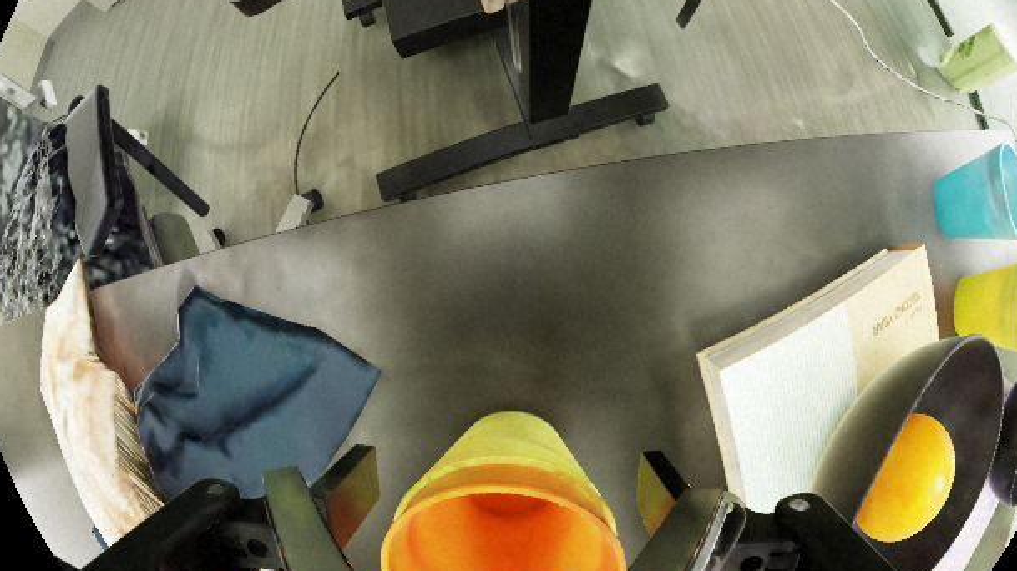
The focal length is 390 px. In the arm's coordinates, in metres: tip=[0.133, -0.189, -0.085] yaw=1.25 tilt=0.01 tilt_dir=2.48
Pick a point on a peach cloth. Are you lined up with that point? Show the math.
Peach cloth: at (107, 381)
Where the gripper would land: (509, 449)
Error right in the image ≈ -0.323 m
Error up in the image ≈ -0.023 m (measured parallel to the ground, though from here the point appears above the landing spot)
Image right, in the arm's axes = (cos(yaw), sin(yaw)) = (cos(1.25), sin(1.25)) = (0.315, 0.949)
Image up, in the arm's axes = (-sin(yaw), cos(yaw)) = (-0.949, 0.315)
Move = error right × image right + error up × image up = -0.323 × (0.315, 0.949) + (-0.023) × (-0.949, 0.315) = (-0.080, -0.314) m
New position = tip + move = (0.133, -0.189) + (-0.080, -0.314) = (0.053, -0.503) m
Length of the move = √((-0.080)² + (-0.314)²) = 0.324 m
Lined up (within 0.02 m)? 0.324 ≥ 0.02, so no
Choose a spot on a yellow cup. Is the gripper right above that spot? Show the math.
Yellow cup: at (966, 284)
Where the gripper would land: (509, 449)
Error right in the image ≈ 0.399 m
Error up in the image ≈ 0.047 m
Image right, in the arm's axes = (cos(yaw), sin(yaw)) = (cos(1.25), sin(1.25)) = (0.315, 0.949)
Image up, in the arm's axes = (-sin(yaw), cos(yaw)) = (-0.949, 0.315)
Move = error right × image right + error up × image up = 0.399 × (0.315, 0.949) + 0.047 × (-0.949, 0.315) = (0.081, 0.393) m
New position = tip + move = (0.133, -0.189) + (0.081, 0.393) = (0.214, 0.204) m
Length of the move = √(0.081² + 0.393²) = 0.401 m
Lined up (within 0.02 m)? 0.401 ≥ 0.02, so no
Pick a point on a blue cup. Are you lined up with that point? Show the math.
Blue cup: at (966, 211)
Where the gripper would land: (509, 449)
Error right in the image ≈ 0.356 m
Error up in the image ≈ 0.108 m
Image right, in the arm's axes = (cos(yaw), sin(yaw)) = (cos(1.25), sin(1.25)) = (0.315, 0.949)
Image up, in the arm's axes = (-sin(yaw), cos(yaw)) = (-0.949, 0.315)
Move = error right × image right + error up × image up = 0.356 × (0.315, 0.949) + 0.108 × (-0.949, 0.315) = (0.010, 0.372) m
New position = tip + move = (0.133, -0.189) + (0.010, 0.372) = (0.143, 0.183) m
Length of the move = √(0.010² + 0.372²) = 0.372 m
Lined up (within 0.02 m)? 0.372 ≥ 0.02, so no
